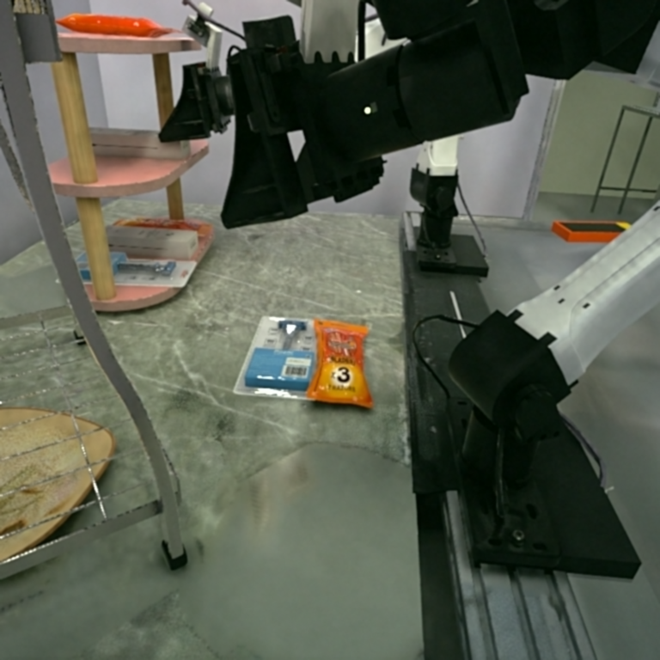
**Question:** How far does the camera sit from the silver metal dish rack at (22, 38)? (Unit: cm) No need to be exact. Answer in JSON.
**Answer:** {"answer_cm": 21}

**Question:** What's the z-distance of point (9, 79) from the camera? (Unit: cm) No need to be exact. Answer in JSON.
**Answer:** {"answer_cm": 20}

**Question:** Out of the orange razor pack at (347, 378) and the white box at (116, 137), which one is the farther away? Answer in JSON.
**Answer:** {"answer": "white box"}

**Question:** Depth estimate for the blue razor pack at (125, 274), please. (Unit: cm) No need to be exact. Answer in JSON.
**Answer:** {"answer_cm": 82}

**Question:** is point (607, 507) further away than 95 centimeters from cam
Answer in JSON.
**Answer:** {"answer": false}

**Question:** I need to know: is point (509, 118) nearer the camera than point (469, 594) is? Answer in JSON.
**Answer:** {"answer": true}

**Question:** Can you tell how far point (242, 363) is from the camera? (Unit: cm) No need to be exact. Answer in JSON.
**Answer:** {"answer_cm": 66}

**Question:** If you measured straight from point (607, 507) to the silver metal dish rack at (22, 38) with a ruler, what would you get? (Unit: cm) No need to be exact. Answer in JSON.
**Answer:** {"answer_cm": 53}

